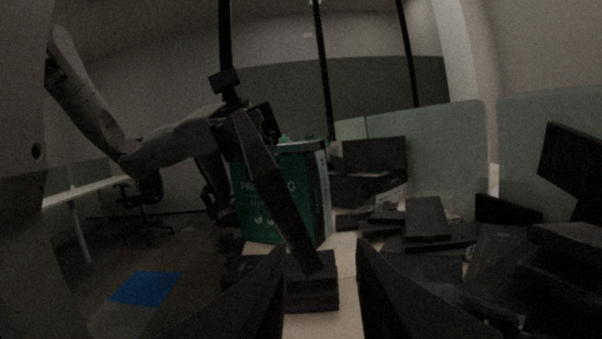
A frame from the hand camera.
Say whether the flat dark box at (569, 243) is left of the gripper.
No
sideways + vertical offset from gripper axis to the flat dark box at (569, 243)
It's 22.0 cm right and 4.4 cm down.
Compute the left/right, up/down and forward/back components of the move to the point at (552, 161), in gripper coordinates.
Move the gripper 37.7 cm right, 4.3 cm down and 17.6 cm forward.
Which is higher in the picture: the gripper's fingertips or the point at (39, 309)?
In the picture, the gripper's fingertips appear higher than the point at (39, 309).
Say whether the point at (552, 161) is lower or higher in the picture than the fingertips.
In the picture, the point at (552, 161) appears higher than the fingertips.
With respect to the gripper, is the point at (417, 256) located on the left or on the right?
Right, judging by the image.
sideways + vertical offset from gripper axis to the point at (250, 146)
Aligning the claw with the point at (250, 146) in the end effector's frame takes 5.0 cm left and 1.8 cm up.
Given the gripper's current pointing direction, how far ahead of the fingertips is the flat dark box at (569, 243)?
The flat dark box at (569, 243): 1.1 cm.
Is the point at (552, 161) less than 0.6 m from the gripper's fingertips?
Yes
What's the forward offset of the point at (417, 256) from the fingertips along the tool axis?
24.6 cm more.
